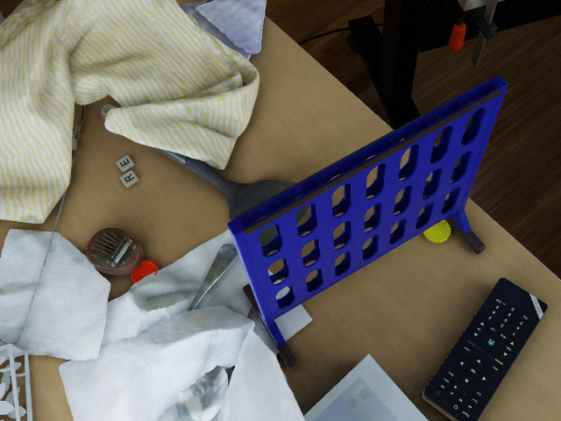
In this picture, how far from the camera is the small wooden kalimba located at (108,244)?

~69.1 cm

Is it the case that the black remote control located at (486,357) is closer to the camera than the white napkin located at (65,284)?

yes

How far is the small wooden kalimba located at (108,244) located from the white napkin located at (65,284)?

~6.9 cm

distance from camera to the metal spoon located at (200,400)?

~61.0 cm

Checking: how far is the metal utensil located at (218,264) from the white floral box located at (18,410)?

~26.0 cm

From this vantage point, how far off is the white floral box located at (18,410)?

~59.2 cm

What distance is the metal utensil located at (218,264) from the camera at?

~67.9 cm

